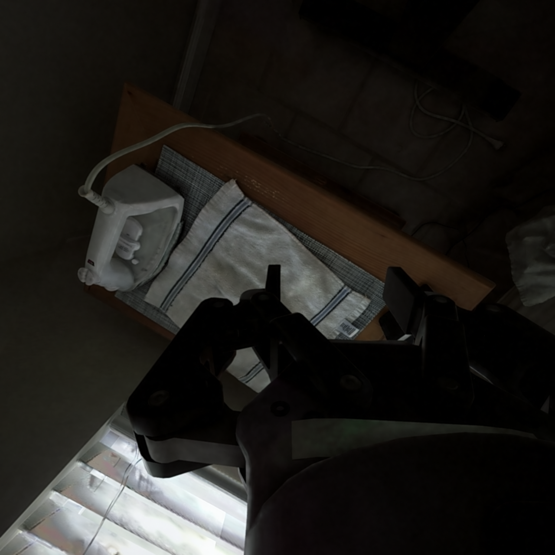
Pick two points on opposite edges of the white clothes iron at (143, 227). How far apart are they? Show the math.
Physical span ~ 13.7 cm
Opposite edges: (93, 227), (185, 227)
Apparent span = 185 - 93 = 92 px
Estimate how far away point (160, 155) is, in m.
0.455
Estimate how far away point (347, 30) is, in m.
0.728
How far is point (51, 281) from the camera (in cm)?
68.5
